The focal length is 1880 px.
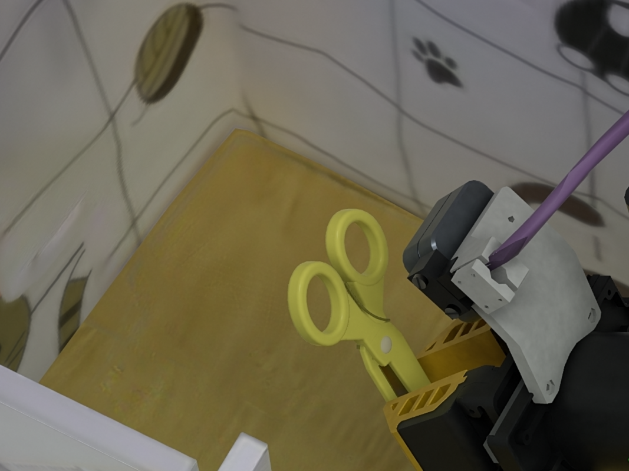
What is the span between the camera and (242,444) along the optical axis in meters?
0.693

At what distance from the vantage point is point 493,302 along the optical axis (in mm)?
696

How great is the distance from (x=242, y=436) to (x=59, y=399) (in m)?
0.069

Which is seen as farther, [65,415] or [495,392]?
[495,392]

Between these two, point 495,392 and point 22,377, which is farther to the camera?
point 495,392

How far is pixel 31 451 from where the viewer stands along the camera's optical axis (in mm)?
705

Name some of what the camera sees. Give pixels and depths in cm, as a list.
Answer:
- yellow scissors (363, 295): 79.5 cm

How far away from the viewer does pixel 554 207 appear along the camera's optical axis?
0.680m

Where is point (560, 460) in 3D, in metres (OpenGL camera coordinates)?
(0.097, -0.089, -0.744)

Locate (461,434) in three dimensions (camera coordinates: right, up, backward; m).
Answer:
(0.059, -0.080, -0.757)

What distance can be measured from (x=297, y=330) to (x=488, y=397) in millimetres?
86

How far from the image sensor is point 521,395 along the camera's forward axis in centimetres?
73.3

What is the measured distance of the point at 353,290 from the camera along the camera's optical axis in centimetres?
79.4

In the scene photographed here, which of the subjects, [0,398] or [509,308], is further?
[509,308]

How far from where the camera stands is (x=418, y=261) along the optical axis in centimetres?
72.8

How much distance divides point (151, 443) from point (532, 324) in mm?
158

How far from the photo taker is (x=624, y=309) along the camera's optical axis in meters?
0.787

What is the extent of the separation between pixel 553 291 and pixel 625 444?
65 millimetres
